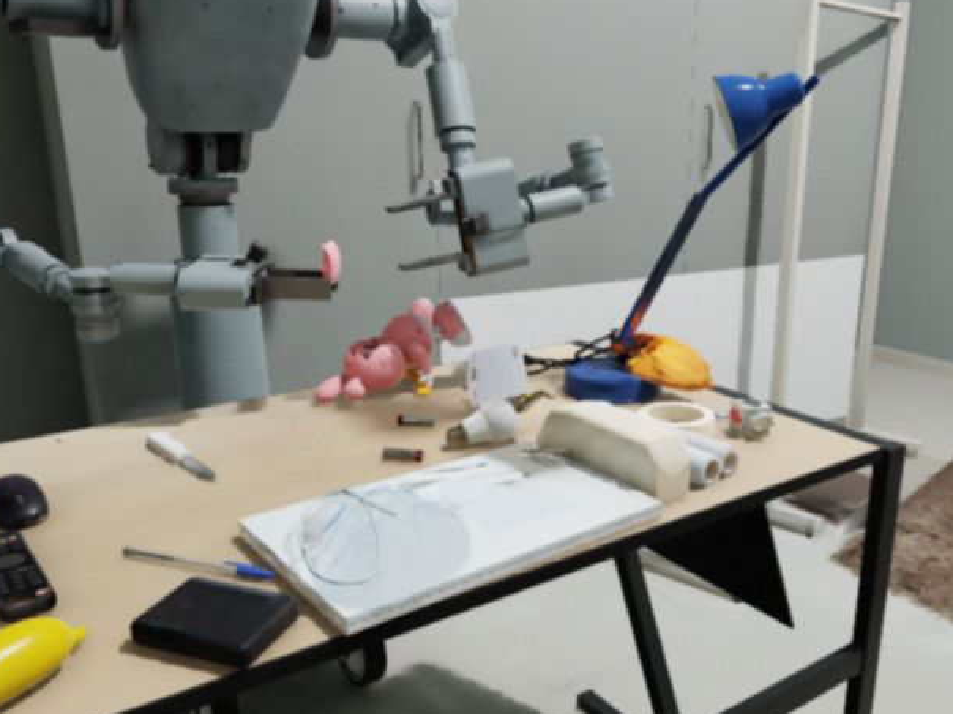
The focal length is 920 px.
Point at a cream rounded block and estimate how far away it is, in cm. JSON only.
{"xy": [644, 464], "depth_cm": 98.4}
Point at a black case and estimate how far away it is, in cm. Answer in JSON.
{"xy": [229, 642], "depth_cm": 69.7}
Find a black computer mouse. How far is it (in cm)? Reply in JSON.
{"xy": [19, 511], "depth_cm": 92.6}
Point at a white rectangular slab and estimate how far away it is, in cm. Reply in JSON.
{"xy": [590, 522], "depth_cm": 91.1}
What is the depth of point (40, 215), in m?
2.220
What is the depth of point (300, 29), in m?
1.525
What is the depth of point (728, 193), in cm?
276.6
